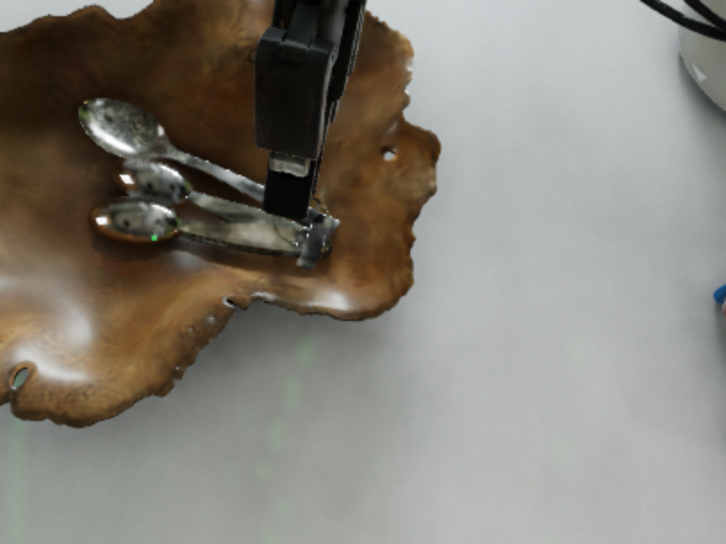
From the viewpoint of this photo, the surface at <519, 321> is forty-seven centimetres away.
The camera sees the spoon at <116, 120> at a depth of forty-nine centimetres.
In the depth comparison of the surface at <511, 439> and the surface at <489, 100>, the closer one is the surface at <511, 439>.
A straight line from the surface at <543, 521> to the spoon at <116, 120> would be thirty-one centimetres long.
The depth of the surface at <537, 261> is forty-nine centimetres.
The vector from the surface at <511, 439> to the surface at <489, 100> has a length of twenty-two centimetres.
